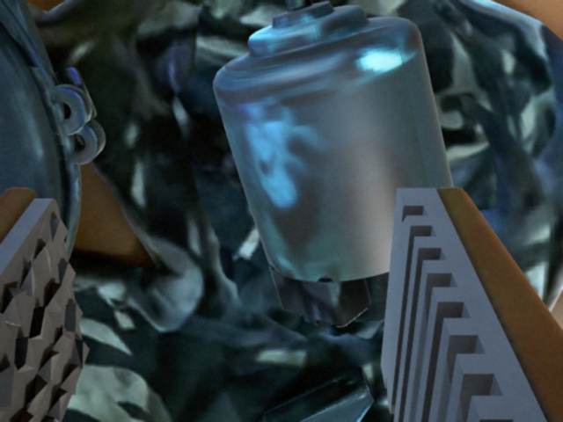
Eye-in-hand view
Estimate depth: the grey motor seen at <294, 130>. Roughly 178 mm from the viewpoint.
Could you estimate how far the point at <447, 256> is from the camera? Looks like 56 mm.
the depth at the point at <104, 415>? Its depth is about 293 mm.
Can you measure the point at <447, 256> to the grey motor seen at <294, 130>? Close to 126 mm.
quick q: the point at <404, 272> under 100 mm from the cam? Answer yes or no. yes
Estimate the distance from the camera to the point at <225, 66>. Close to 201 mm.
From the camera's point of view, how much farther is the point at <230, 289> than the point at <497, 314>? My estimate is 221 mm.
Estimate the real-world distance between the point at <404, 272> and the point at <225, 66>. Just about 149 mm.
